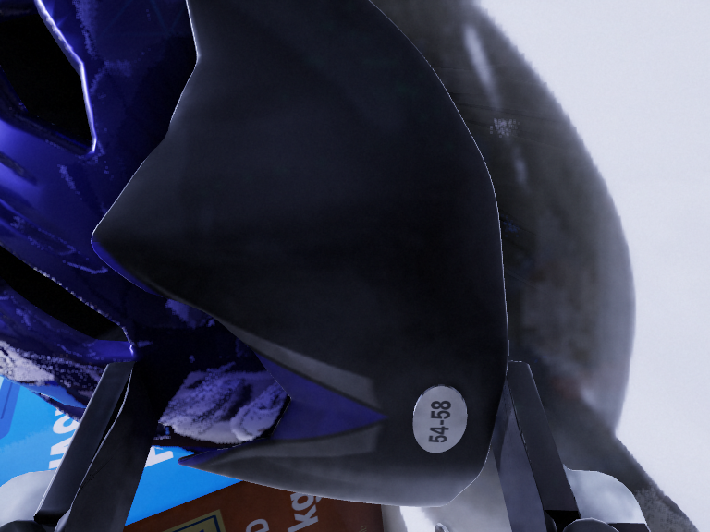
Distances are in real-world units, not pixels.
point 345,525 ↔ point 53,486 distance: 9.3 inches
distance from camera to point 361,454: 5.2 inches
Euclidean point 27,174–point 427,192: 3.5 inches
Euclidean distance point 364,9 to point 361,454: 4.0 inches
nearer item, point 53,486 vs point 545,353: point 53,486
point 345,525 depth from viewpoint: 11.9 inches
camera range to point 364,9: 4.2 inches
